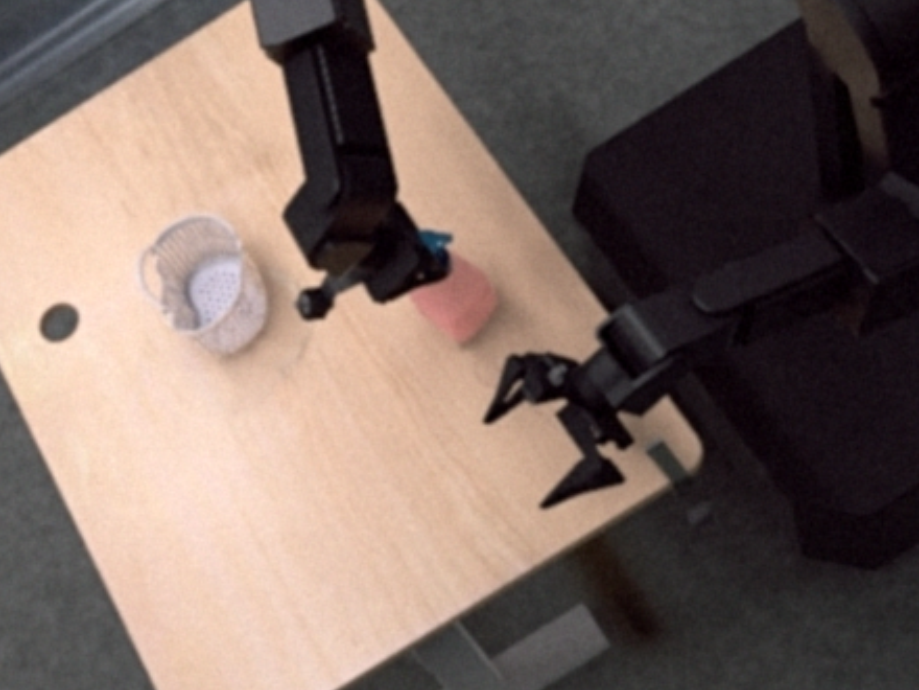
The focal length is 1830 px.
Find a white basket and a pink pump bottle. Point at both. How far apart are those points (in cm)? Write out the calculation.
White basket: at (203, 337), depth ≈ 203.9 cm
Pink pump bottle: at (468, 289), depth ≈ 186.8 cm
Offset in the image plane ≈ 28.1 cm
Depth offset = 203.9 - 186.8 = 17.1 cm
Straight-line distance = √(offset in the image plane² + depth offset²) = √(28.1² + 17.1²) = 32.9 cm
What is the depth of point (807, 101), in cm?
234.2
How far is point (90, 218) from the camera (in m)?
2.163
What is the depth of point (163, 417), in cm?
201.4
